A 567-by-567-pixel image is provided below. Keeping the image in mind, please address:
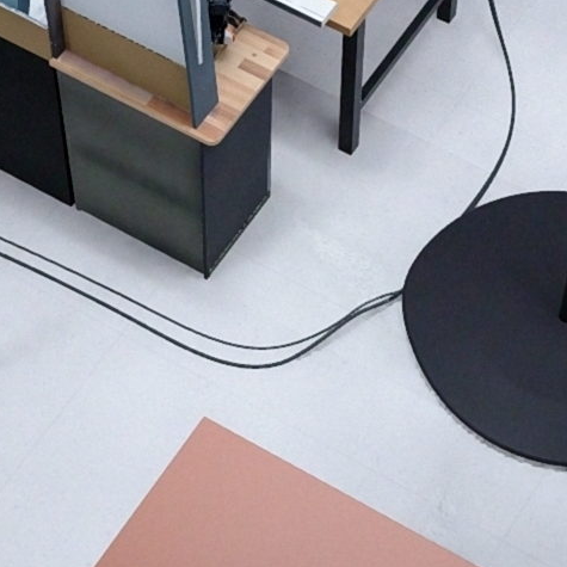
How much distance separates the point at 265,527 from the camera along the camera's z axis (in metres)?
3.63

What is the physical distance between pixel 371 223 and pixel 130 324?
57.8 cm

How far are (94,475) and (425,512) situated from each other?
2.208 feet

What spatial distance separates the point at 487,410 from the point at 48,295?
0.97 metres

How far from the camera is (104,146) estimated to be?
4580mm

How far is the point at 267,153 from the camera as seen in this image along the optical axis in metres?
4.73

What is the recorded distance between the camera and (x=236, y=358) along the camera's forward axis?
4662 millimetres

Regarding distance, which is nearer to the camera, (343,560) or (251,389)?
(343,560)

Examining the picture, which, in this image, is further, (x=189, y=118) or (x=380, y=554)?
(x=189, y=118)

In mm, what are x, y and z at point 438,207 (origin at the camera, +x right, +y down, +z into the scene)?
(341, -168, 4873)

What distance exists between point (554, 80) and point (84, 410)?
1.34 meters

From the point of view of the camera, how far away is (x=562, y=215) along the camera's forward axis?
4.82m

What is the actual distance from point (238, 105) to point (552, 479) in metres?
0.99

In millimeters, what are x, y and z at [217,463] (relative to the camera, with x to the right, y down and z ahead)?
(-109, 299, 3692)

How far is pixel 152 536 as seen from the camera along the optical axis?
361.9 centimetres

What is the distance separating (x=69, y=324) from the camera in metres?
4.71

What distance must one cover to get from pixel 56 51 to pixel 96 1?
0.20 metres

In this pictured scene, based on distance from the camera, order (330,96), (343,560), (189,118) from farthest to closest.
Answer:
(330,96)
(189,118)
(343,560)

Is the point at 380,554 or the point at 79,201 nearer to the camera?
the point at 380,554

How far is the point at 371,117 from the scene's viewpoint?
500.5 cm

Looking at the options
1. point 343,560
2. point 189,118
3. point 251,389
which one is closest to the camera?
point 343,560

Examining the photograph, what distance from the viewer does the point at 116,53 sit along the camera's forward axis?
14.230ft

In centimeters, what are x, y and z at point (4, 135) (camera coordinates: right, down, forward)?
(-60.2, -31.9, 478.0)
